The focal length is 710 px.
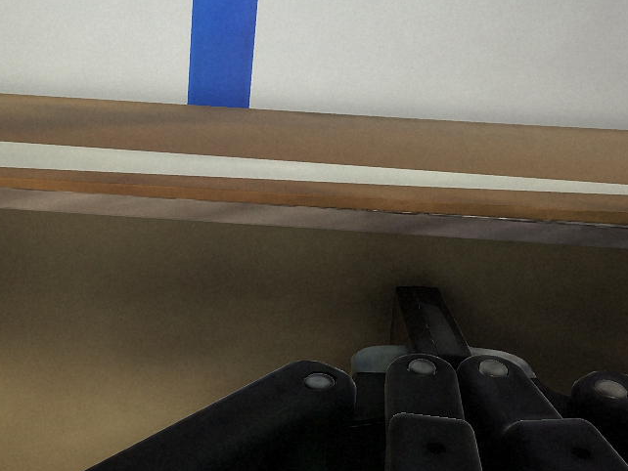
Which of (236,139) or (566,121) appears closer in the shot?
(236,139)

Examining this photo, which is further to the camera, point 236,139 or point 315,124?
point 315,124

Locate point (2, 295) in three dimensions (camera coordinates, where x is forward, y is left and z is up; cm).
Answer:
(16.5, 7.3, -1.4)

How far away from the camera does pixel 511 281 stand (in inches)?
6.57

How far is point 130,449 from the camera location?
3.76 inches

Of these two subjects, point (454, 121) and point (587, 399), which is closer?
point (587, 399)

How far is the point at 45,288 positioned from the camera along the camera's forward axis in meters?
0.16

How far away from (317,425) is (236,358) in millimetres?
64

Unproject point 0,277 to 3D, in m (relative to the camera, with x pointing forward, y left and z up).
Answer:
(0.163, 0.073, -0.010)

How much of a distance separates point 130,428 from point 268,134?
0.327 ft

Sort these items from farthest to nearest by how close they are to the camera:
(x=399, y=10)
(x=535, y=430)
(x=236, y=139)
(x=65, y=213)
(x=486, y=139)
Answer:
(x=399, y=10) → (x=486, y=139) → (x=236, y=139) → (x=65, y=213) → (x=535, y=430)

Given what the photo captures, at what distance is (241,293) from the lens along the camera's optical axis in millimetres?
166

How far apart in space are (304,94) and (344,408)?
18.0 centimetres

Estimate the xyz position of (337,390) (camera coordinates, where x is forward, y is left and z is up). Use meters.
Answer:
(0.113, -0.004, -0.025)

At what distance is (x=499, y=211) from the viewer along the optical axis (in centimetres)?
16.2

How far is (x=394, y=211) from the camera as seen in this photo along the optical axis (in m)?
0.16

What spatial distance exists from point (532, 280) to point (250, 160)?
2.94 inches

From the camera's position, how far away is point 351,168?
0.590ft

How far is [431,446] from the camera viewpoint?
0.307 feet

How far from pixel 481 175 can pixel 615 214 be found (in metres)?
0.03

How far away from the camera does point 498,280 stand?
0.17m

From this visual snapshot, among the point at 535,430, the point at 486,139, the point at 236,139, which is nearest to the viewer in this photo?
the point at 535,430

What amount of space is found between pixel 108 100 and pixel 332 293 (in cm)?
14.7
